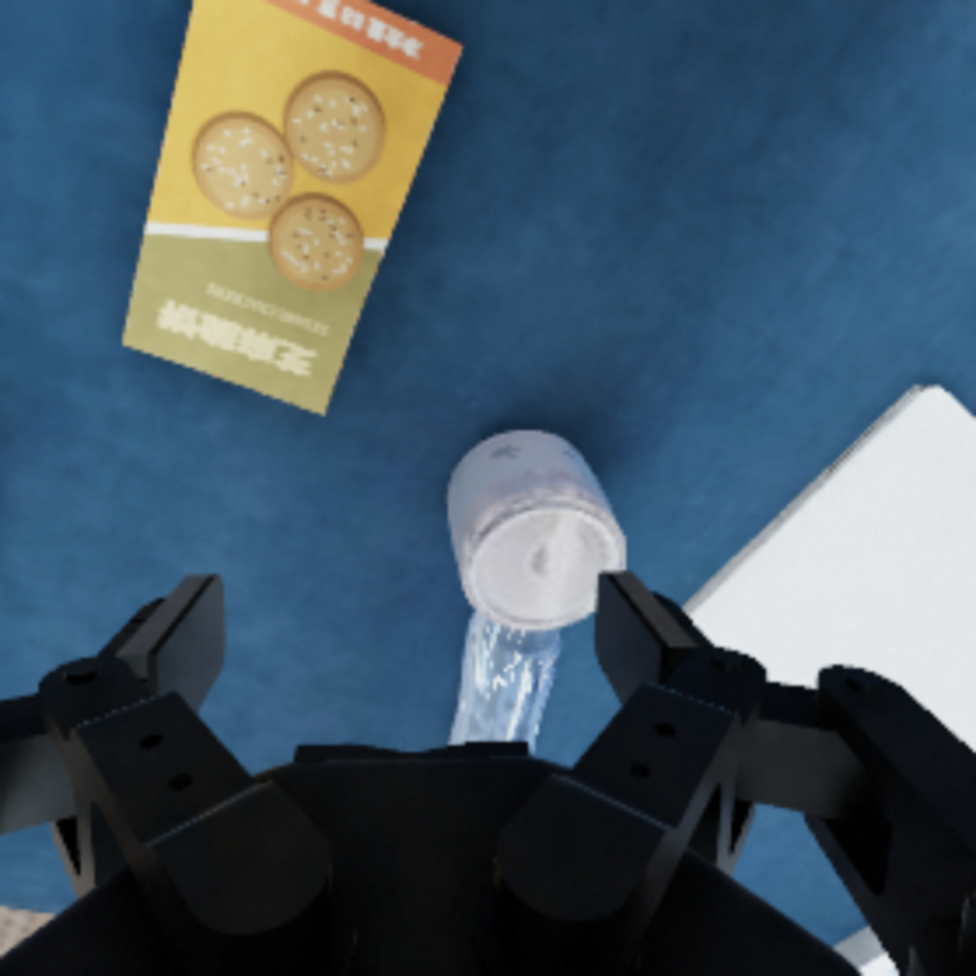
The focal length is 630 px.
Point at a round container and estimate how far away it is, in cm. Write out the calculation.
Pixel: (543, 564)
Edge pixels: (459, 557), (626, 557)
Size in the image = 626 - 459 = 167 px
Real size ≈ 7.0 cm
Depth = focal length * real size / size in the image = 630 * 7.0 / 167 = 26.4 cm
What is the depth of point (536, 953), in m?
0.052
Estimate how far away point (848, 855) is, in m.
0.089
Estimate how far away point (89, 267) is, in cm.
26.3
